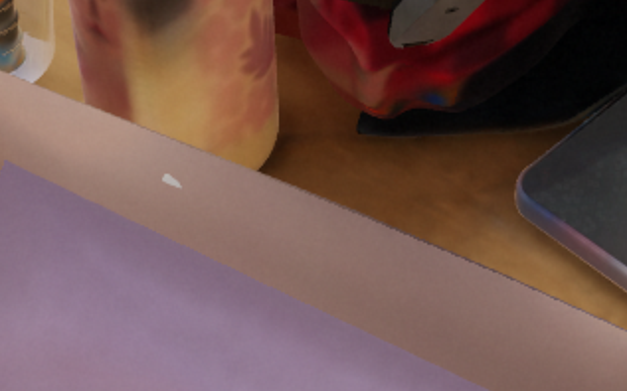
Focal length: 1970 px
Where along the depth axis is the surface at 608,40, counting from the camera, in centimetres?
81.2
Estimate the distance from the camera to the surface at 424,332. Measure in centimetres.
47.7
Say the depth of the surface at 236,295. Measure in centimetres.
47.6
So how far away from us is the surface at 307,220 in this picture, in centimetres?
46.4
